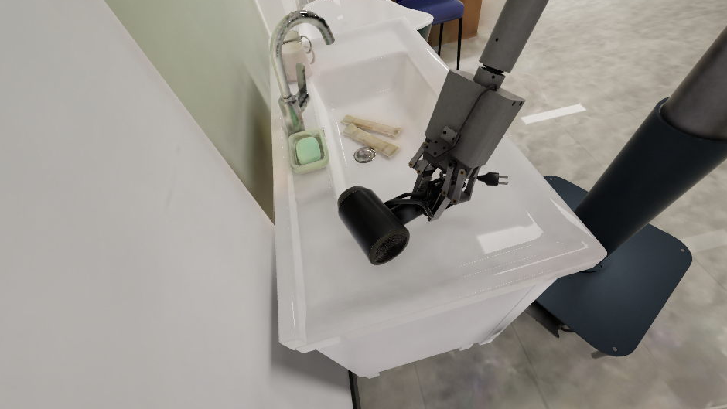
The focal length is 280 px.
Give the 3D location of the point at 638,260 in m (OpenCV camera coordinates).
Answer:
(0.932, 0.185, 0.936)

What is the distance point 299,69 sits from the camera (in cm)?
66.8

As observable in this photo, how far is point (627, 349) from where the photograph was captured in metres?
0.803

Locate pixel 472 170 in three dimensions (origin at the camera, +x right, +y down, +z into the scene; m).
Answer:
(0.149, -0.047, 0.378)

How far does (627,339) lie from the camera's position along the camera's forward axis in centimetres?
81.6

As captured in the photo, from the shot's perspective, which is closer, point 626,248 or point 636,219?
point 636,219

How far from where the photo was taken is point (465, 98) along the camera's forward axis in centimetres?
34.8

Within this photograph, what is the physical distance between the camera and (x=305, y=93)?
0.709 m

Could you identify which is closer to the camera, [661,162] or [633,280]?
[661,162]

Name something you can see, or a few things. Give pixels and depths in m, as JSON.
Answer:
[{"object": "black hair dryer", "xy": [368, 222], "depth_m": 0.405}, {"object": "sachet", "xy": [389, 130], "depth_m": 0.878}, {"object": "chrome sink tap", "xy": [294, 120], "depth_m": 0.673}]

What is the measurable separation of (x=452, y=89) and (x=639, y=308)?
3.288ft

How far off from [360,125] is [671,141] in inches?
29.09

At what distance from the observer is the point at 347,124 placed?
934 millimetres

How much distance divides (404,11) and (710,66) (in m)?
1.525

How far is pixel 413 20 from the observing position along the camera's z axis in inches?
61.89

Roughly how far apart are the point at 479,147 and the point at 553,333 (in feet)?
3.084

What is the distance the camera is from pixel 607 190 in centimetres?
71.7

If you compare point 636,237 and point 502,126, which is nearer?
point 502,126
